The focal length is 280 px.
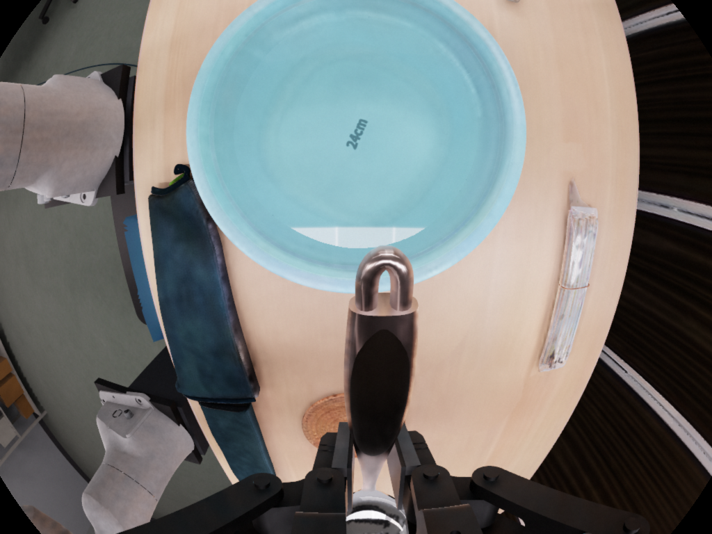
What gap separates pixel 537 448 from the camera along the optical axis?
0.427 meters

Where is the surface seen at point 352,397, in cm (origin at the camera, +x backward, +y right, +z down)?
(-6.6, -0.1, 3.2)

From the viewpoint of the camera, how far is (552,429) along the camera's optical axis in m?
0.409

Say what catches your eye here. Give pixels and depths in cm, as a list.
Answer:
- metal ladle (374, 421): 6.9 cm

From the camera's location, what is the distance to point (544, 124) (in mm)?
250

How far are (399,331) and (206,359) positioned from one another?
1.089 ft

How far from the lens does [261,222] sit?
0.215m

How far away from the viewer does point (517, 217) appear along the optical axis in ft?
0.933

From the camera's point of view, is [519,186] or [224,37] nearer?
[224,37]

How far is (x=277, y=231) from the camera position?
0.221 metres

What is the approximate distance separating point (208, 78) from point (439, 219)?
0.713 feet

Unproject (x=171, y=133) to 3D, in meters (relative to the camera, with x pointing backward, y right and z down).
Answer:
(-0.249, -0.208, -0.150)

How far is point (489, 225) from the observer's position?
0.195m

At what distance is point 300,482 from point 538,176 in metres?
0.347

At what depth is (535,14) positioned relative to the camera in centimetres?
20.2

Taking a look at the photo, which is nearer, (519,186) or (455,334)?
(519,186)

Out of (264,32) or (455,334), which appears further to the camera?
(455,334)

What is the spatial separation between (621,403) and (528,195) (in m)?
0.909
